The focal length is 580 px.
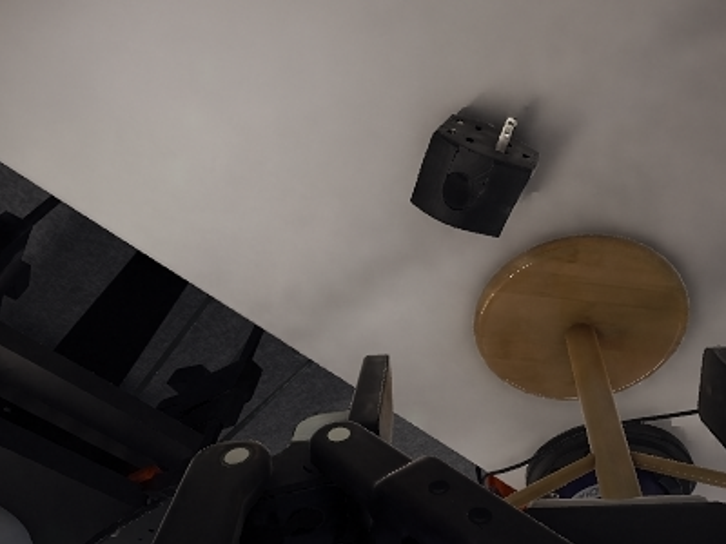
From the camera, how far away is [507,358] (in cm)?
45.4

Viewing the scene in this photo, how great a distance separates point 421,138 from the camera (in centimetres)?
37.0

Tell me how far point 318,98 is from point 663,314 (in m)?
0.291

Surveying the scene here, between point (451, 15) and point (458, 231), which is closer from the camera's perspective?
point (451, 15)

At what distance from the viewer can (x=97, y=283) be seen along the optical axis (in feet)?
4.908

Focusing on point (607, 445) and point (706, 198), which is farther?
point (706, 198)

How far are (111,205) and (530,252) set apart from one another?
30.0 centimetres

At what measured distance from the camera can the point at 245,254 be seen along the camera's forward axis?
1.464 feet

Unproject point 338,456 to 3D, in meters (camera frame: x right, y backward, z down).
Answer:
(-0.004, -0.106, 0.033)

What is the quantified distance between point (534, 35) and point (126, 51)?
0.243m

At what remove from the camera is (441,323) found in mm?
461

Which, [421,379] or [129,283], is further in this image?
[129,283]

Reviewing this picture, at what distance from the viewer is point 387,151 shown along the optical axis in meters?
0.379

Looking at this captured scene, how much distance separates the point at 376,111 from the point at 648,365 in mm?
291

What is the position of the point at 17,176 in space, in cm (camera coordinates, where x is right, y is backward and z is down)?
(-73.0, -133.9, -20.5)

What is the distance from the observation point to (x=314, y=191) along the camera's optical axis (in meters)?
0.405

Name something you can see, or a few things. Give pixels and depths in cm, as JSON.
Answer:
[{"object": "travel adapter", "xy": [480, 167], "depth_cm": 32.0}, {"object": "wooden holder", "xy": [592, 345], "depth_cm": 40.4}]

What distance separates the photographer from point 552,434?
52.3cm
